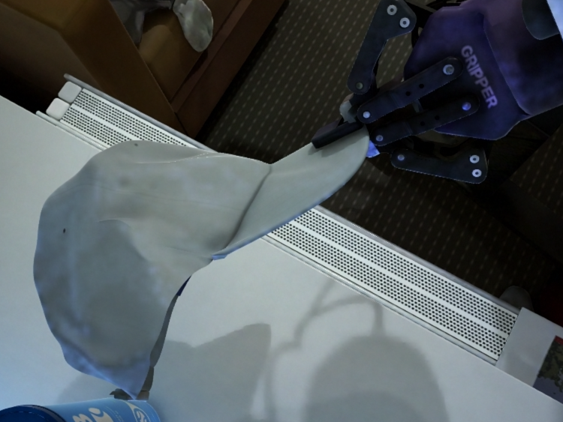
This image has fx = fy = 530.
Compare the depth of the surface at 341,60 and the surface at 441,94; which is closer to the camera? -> the surface at 441,94
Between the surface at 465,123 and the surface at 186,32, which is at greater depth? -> the surface at 186,32
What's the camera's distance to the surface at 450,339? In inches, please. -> 27.5 inches
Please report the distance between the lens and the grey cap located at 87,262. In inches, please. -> 11.2 inches
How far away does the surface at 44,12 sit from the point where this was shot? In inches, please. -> 31.0 inches
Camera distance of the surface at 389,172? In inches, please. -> 55.6 inches
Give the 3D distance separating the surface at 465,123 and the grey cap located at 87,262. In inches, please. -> 9.1 inches
